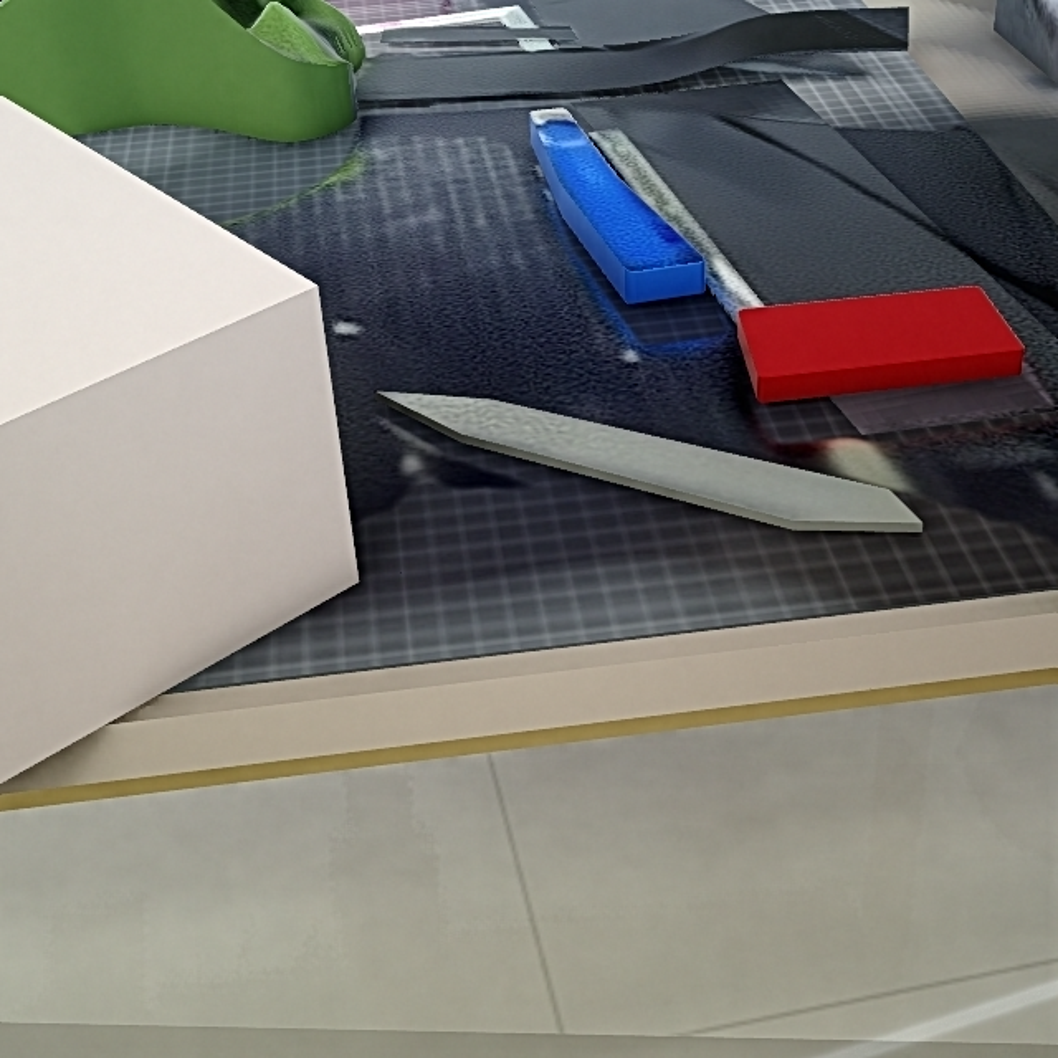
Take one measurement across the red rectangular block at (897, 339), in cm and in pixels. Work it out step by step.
Physical size ≈ 9.4 cm
Endpoints: (743, 357), (1009, 327)
Size in the image = √((1009 − 743)² + (357 − 327)²) = 268 px
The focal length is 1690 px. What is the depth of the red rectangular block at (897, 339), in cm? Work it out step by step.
Depth = focal length × physical size ÷ size in the image = 1690 × 9.4 ÷ 268 = 59.3 cm
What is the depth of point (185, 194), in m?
0.748
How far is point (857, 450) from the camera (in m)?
0.554
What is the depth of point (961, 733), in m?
1.541
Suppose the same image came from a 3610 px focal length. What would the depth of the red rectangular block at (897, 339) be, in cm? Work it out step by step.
Depth = focal length × physical size ÷ size in the image = 3610 × 9.4 ÷ 268 = 126.6 cm
